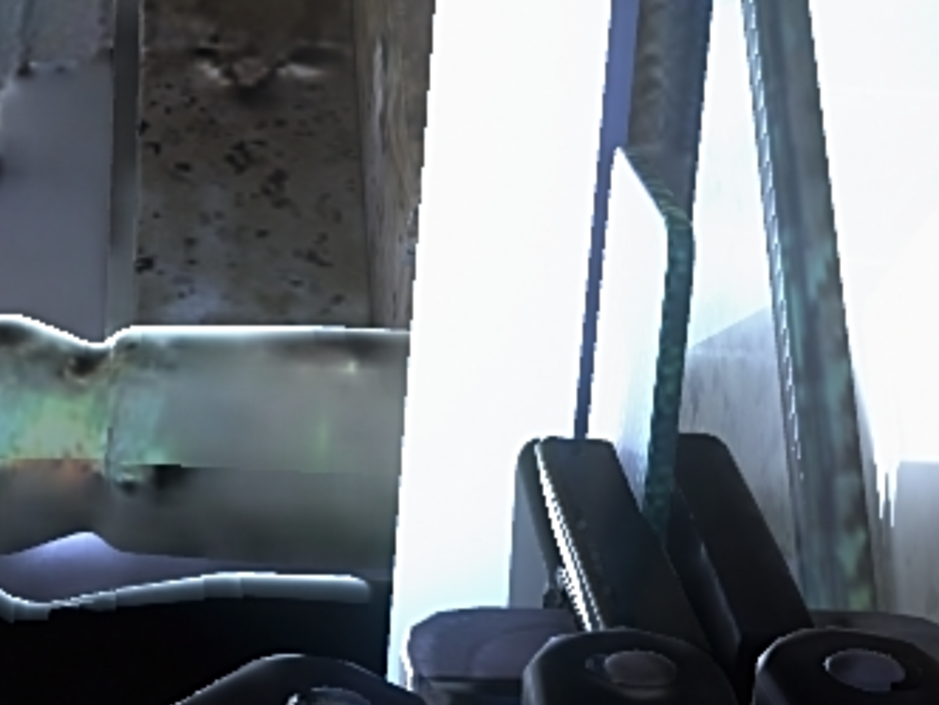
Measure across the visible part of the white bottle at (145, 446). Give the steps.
True span ≈ 7.8 cm
Endpoints: (141, 554), (150, 325)
Span in the image = √((150 − 141)² + (554 − 325)²) = 229 px
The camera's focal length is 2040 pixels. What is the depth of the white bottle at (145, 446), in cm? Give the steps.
Distance = focal length × true span / span in the image = 2040 × 7.8 / 229 = 69.5 cm
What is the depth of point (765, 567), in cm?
14.2
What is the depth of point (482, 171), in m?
0.258
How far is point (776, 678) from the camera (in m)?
0.124
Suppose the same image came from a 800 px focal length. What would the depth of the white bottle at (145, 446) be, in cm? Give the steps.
Distance = focal length × true span / span in the image = 800 × 7.8 / 229 = 27.2 cm
